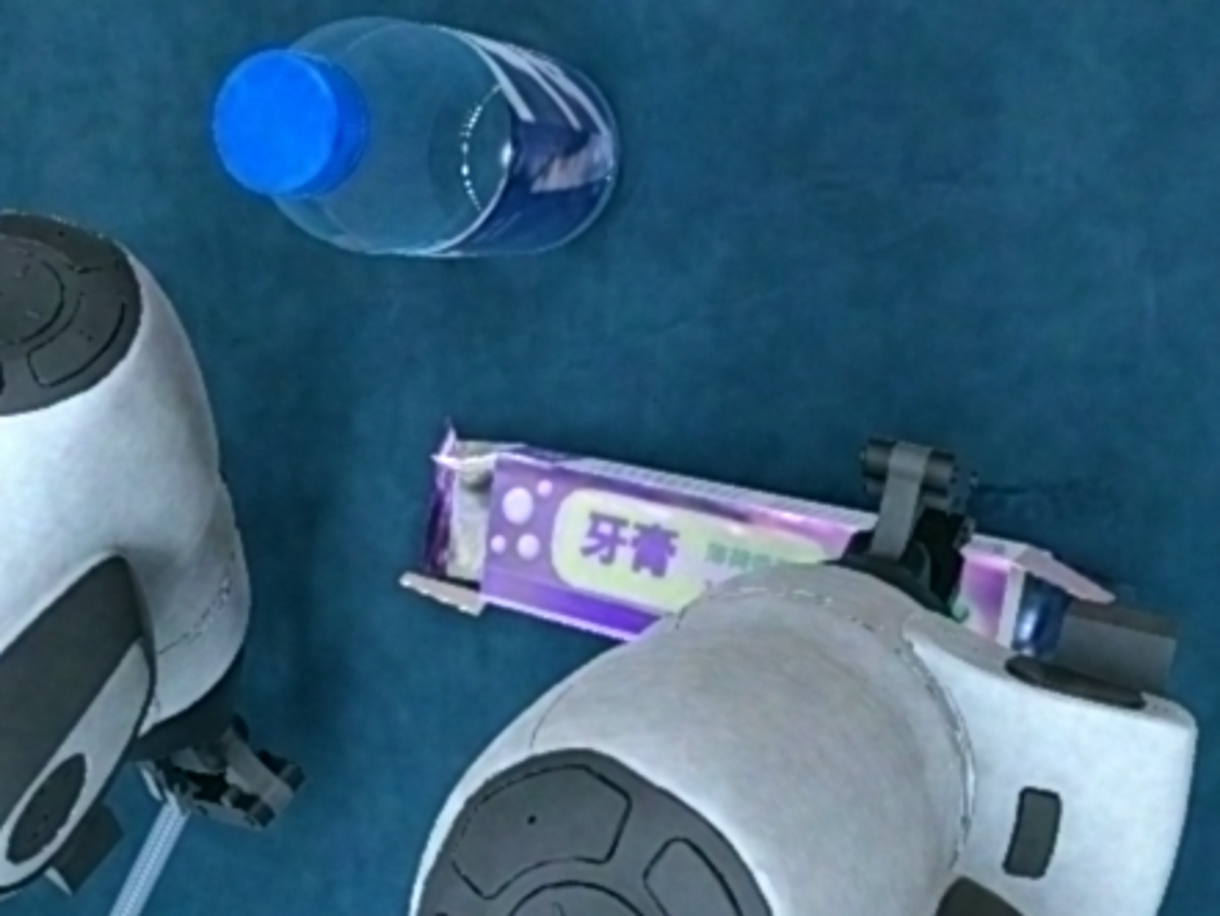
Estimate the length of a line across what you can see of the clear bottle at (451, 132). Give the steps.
Real size ≈ 6.7 cm
Endpoints: (435, 256), (464, 33)
Size in pixels = √((464 - 435)² + (256 - 33)²) = 225 px
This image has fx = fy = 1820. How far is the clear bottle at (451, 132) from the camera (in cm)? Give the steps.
Depth = focal length × real size / size in pixels = 1820 × 6.7 / 225 = 54.2 cm
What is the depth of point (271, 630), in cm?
74.0
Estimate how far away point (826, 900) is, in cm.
30.7
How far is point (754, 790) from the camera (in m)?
0.310
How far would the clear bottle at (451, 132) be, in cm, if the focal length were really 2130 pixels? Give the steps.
Depth = focal length × real size / size in pixels = 2130 × 6.7 / 225 = 63.4 cm
